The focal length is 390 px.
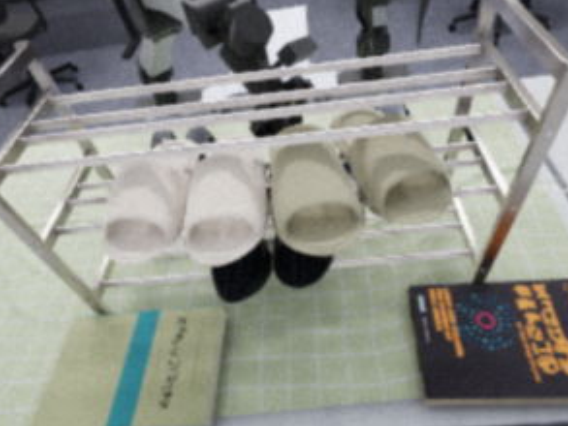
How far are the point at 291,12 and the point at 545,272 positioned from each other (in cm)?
132.0

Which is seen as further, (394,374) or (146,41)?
(146,41)

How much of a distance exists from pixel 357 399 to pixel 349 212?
0.903 ft

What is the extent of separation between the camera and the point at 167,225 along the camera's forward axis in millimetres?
504

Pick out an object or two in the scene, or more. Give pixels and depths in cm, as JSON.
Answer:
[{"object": "black book", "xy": [458, 335], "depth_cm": 54.2}, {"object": "beige slipper", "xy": [311, 200], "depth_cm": 45.9}, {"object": "white slipper", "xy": [223, 184], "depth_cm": 49.1}]

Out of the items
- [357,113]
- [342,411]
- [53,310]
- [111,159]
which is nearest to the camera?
[111,159]

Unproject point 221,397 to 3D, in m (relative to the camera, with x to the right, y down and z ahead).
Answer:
(-0.091, 0.279, 0.582)

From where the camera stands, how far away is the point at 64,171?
106.6 centimetres

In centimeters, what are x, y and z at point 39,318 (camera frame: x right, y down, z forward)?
(-45.0, 19.7, 74.8)

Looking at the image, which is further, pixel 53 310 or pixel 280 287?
pixel 53 310

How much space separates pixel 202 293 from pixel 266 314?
134 mm

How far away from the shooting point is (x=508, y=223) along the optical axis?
1.602ft

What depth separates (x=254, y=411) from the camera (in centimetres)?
55.9

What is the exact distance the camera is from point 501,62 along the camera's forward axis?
1.519 ft

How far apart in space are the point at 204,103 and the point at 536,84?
0.882 metres

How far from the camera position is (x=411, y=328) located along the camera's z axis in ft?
1.955

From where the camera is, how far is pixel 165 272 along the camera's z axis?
770mm

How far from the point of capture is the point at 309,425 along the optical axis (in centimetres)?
53.3
